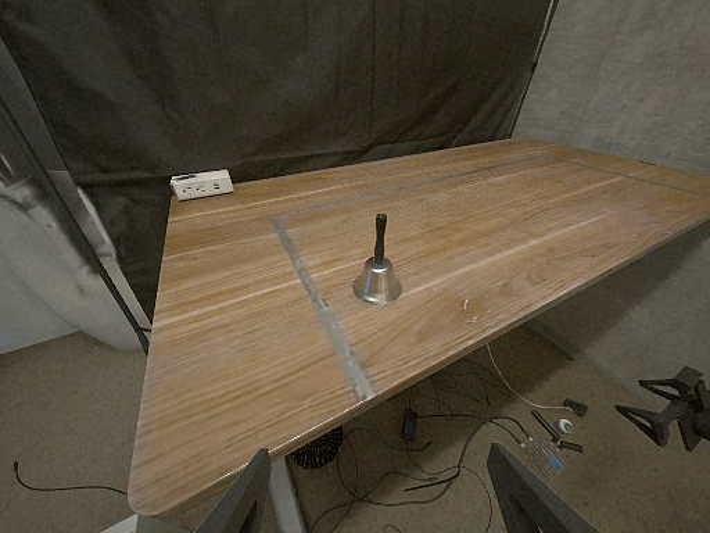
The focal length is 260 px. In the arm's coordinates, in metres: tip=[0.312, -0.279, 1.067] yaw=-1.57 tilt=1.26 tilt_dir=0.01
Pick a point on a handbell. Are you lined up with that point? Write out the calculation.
Handbell: at (382, 288)
Going straight down, the gripper lands: below the picture
Gap right in the picture: about 0.027 m
Gap up in the picture: about 0.239 m
Picture right, in the arm's axes = (cos(yaw), sin(yaw)) = (cos(-1.57), sin(-1.57)) = (0.001, -1.000)
Picture up, in the arm's axes = (-sin(yaw), cos(yaw)) = (1.000, 0.001)
Move = gap right * picture right + gap up * picture up = 0.027 * (0.001, -1.000) + 0.239 * (1.000, 0.001) = (0.239, -0.027) m
Target = tip + move = (0.312, -0.279) + (0.239, -0.027) = (0.551, -0.306) m
Length of the move = sqrt(0.239^2 + (-0.027)^2) = 0.241 m
Lined up (within 0.02 m)? 0.241 >= 0.02, so no
